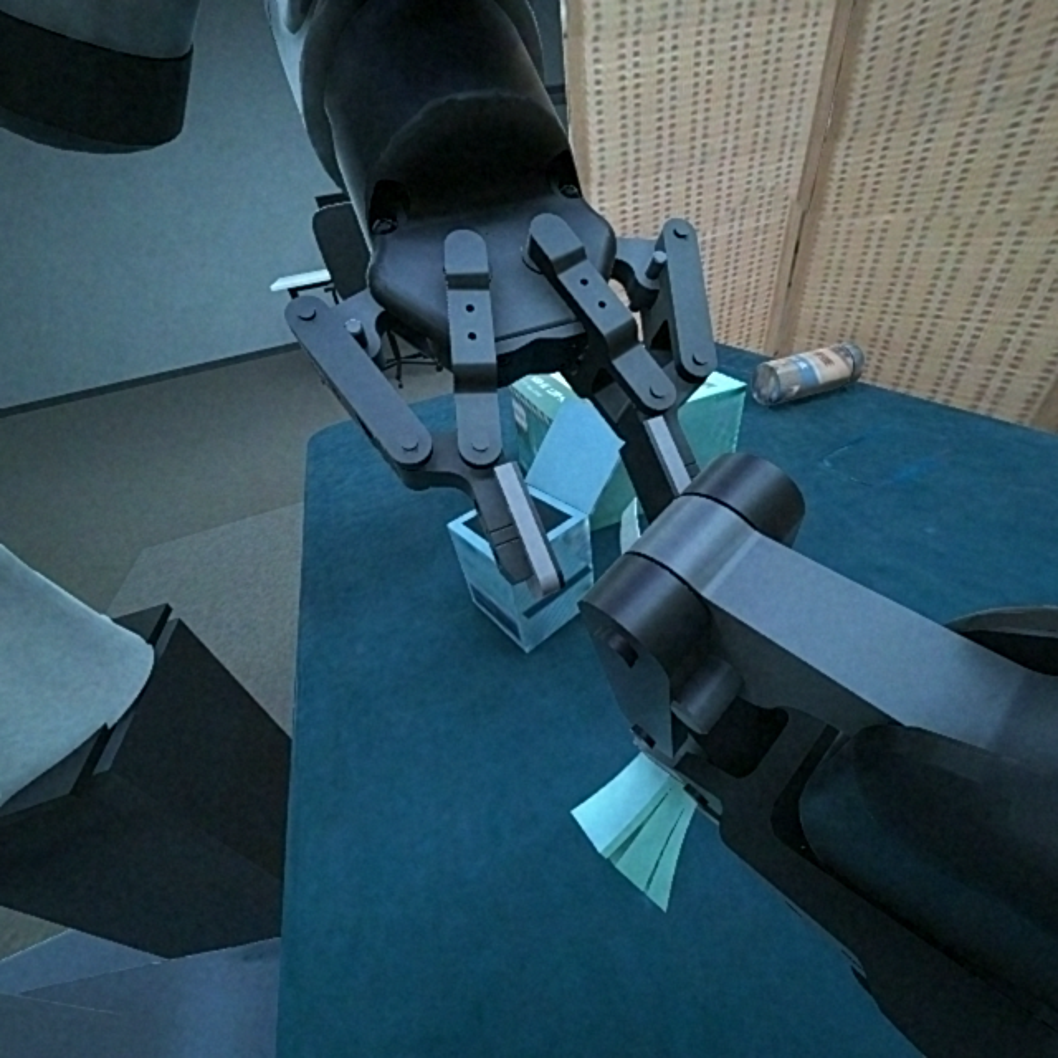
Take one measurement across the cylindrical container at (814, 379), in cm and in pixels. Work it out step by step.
Actual span ≈ 4.8 cm
Edges: (797, 355), (807, 394)
Span in the image = sqrt((807 - 797)^2 + (394 - 355)^2) = 40 px
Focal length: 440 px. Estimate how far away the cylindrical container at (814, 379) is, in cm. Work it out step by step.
Distance from the camera = focal length * actual span / span in the image = 440 * 4.8 / 40 = 52.8 cm
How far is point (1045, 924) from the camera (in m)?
0.024
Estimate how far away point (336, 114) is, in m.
0.135
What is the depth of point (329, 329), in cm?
12.3
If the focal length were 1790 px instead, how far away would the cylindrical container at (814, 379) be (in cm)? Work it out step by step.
Distance from the camera = focal length * actual span / span in the image = 1790 * 4.8 / 40 = 214.8 cm
